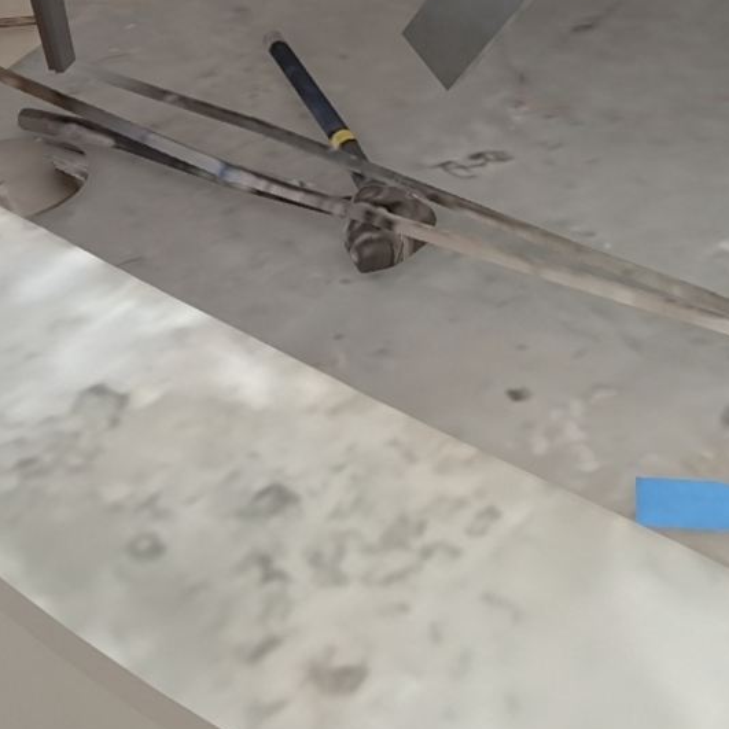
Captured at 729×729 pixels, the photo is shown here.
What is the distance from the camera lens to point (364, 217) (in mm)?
643

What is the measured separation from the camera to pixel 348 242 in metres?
0.653

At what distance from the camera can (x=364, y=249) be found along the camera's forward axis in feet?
2.126

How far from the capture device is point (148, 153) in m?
0.743

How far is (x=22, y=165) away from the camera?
755 mm

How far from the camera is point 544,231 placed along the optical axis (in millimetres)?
648
